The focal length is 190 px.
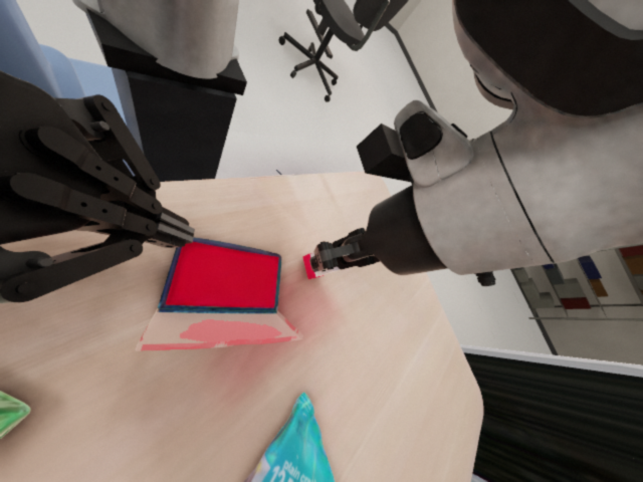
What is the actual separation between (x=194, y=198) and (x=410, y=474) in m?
0.534

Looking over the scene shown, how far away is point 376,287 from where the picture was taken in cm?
39.3

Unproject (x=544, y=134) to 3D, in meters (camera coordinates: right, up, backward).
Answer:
(0.098, 0.047, -0.083)

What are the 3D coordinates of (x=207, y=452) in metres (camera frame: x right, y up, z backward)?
(-0.110, -0.203, -0.182)

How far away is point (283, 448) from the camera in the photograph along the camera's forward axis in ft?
0.651

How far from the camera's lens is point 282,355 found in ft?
0.813

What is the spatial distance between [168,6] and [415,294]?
2.034ft

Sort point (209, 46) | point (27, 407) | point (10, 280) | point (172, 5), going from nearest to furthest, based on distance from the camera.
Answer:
point (10, 280) → point (27, 407) → point (172, 5) → point (209, 46)

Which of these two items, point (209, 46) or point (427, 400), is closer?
point (209, 46)

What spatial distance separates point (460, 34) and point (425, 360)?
51.1cm

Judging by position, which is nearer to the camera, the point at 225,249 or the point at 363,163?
the point at 363,163

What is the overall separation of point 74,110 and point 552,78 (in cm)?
23.3

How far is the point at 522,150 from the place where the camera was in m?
0.089

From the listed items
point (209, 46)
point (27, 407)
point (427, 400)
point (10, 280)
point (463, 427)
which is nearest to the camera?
point (10, 280)

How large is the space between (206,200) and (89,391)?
0.669 feet

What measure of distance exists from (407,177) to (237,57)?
369 mm

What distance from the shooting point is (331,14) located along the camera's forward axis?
132.8 centimetres

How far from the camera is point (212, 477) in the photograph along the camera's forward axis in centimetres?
17.9

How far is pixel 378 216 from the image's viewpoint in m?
0.161

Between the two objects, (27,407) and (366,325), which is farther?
(366,325)

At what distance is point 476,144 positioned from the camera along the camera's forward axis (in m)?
0.111

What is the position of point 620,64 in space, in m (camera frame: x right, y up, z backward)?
(0.091, 0.054, -0.058)

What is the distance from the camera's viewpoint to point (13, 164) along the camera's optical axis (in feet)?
0.276
